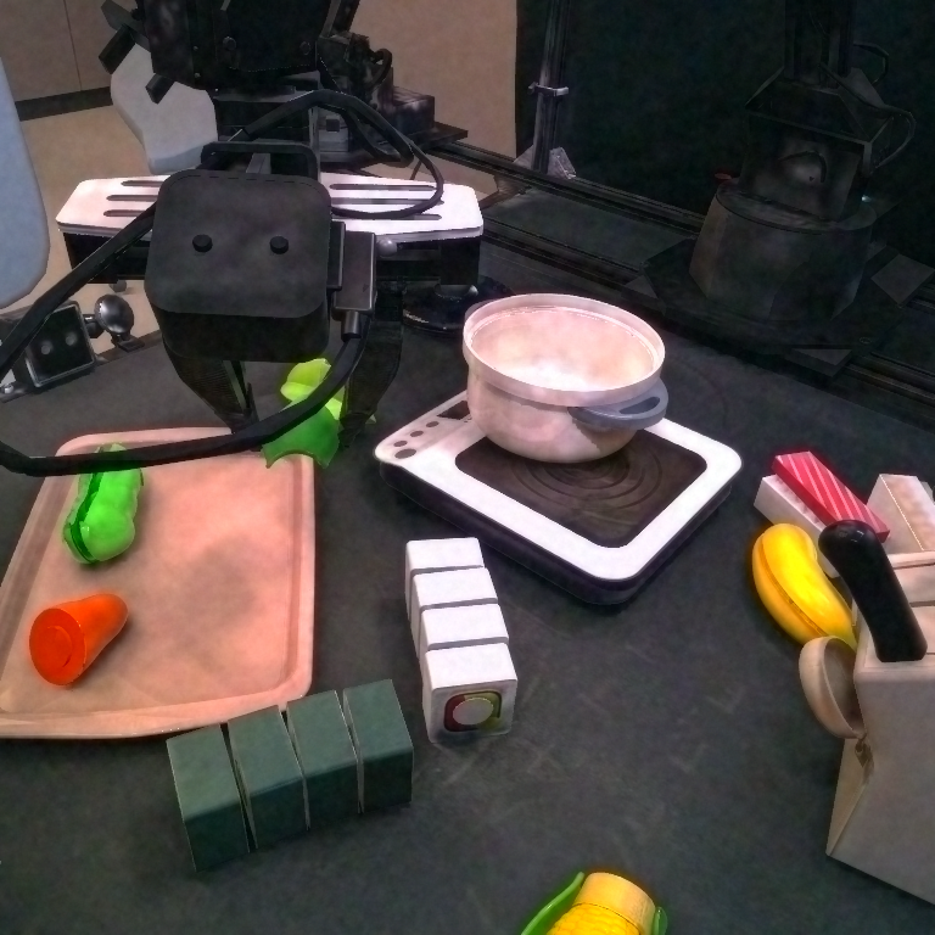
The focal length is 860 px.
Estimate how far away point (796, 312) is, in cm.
67.5
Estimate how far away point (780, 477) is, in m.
0.511
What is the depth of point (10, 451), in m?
0.220
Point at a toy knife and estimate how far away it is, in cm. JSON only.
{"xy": [871, 584], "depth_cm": 27.5}
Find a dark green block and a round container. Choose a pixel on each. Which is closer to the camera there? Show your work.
Dark green block: pixel (253, 734), depth ≈ 33.2 cm
Round container: pixel (543, 374), depth ≈ 56.5 cm
Comparison: 33.2 < 56.5
Closer: dark green block
